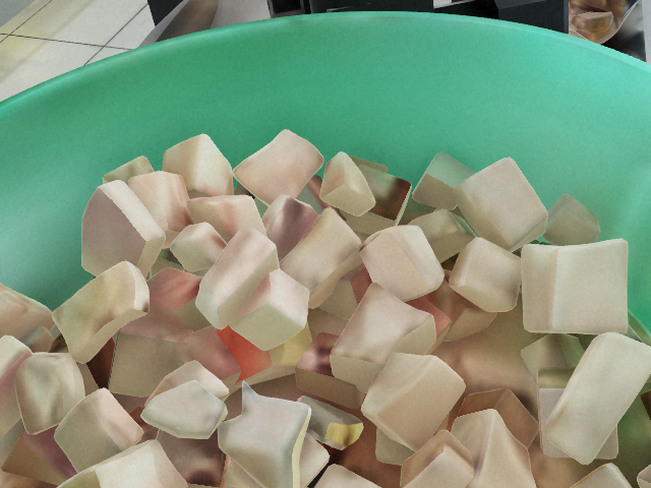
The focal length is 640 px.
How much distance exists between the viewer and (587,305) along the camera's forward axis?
0.178 meters

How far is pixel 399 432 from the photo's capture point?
171mm

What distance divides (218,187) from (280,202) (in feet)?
0.079

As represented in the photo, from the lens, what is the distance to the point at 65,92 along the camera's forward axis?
225mm

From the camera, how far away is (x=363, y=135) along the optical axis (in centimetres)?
27.5

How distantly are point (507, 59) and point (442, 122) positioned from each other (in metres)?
0.038

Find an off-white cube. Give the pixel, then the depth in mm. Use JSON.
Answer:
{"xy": [494, 203], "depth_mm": 210}

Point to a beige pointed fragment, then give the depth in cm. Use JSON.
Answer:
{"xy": [271, 423], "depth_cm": 17.1}

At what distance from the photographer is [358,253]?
21.9cm

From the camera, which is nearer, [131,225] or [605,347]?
[605,347]

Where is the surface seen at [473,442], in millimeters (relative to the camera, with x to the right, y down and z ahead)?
(39, 52, 167)

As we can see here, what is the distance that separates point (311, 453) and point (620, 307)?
9.6 centimetres

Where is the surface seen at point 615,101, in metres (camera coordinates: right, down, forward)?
(0.097, -0.048, 0.213)

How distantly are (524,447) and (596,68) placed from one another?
126mm

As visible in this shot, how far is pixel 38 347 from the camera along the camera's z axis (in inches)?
8.69

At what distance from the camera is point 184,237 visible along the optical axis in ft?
0.669

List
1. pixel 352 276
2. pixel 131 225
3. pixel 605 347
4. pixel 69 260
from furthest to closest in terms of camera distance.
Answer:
pixel 69 260, pixel 352 276, pixel 131 225, pixel 605 347

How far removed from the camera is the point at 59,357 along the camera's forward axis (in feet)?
0.647

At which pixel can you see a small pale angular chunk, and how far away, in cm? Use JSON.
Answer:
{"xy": [187, 399], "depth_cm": 17.4}

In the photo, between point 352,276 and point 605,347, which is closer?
point 605,347
